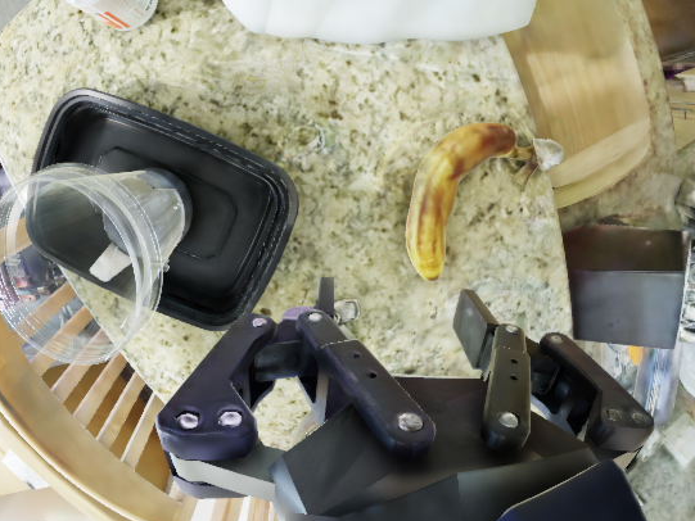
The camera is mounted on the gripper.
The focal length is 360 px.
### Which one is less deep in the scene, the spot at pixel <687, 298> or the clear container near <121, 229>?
clear container near <121, 229>

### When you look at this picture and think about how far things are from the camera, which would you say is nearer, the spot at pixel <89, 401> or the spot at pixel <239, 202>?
spot at pixel <239, 202>

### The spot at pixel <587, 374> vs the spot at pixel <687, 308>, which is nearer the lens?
spot at pixel <587, 374>

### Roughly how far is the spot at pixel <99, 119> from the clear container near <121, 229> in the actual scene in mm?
197

